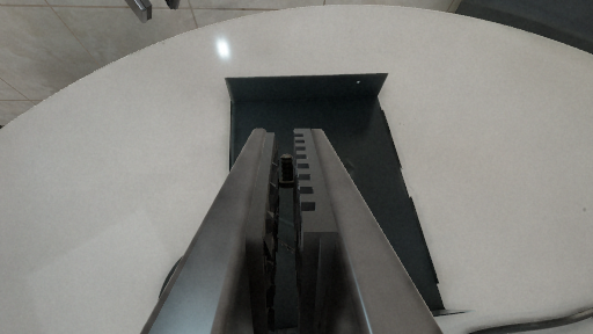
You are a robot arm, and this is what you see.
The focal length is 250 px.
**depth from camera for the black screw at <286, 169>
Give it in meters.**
About 0.066 m.

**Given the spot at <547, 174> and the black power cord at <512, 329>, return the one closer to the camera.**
The black power cord at <512, 329>.

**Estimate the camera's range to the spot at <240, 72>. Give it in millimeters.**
About 315 mm.

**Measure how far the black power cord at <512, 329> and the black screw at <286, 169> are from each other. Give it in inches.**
About 9.9 in.

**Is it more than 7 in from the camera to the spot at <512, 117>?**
Yes.

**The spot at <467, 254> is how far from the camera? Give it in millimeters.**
About 226 mm.

